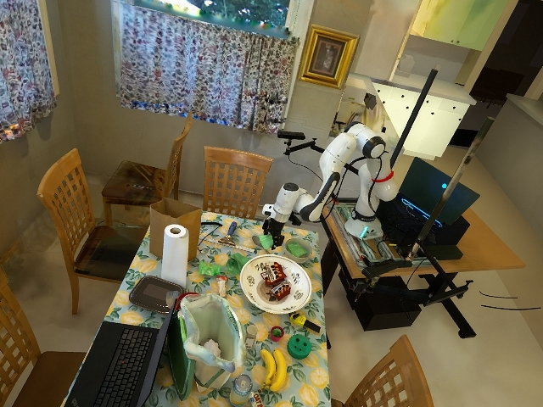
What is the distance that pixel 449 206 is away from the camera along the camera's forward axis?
1923 mm

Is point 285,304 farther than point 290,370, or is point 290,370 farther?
point 285,304

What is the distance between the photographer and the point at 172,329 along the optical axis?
4.265 ft

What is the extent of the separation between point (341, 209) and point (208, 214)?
0.83m

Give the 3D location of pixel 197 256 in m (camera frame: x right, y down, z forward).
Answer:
(-0.360, 0.257, 1.764)

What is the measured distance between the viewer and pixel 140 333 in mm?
1383

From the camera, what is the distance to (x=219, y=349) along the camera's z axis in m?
1.34

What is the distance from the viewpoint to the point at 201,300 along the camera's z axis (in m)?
1.29

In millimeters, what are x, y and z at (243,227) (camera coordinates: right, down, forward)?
(-156, 132, 1994)

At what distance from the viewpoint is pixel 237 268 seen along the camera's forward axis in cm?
175.2

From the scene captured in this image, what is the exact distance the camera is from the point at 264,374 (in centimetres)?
136.8

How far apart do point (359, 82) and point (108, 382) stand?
101.21 inches

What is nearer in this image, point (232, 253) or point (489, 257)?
point (232, 253)

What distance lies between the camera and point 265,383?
131.1 centimetres

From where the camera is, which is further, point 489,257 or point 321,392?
point 489,257

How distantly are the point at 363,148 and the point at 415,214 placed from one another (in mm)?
666

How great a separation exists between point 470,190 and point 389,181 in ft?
1.36
